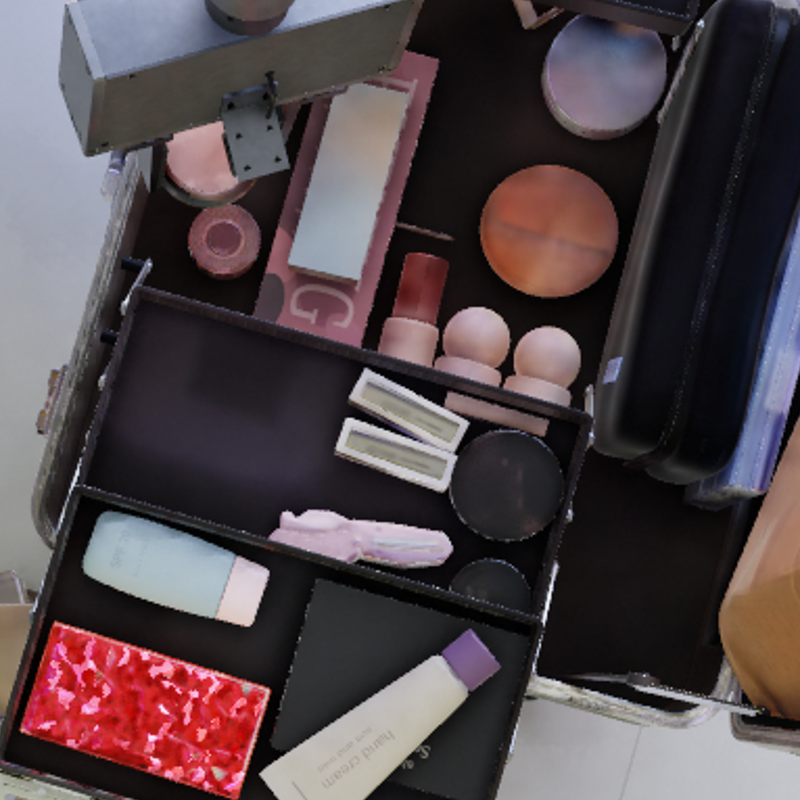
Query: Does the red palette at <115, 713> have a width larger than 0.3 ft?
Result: No
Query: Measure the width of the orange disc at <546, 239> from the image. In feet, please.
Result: 0.3
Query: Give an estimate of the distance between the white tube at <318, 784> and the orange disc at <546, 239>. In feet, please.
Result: 1.2
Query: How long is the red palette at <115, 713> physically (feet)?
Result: 0.4
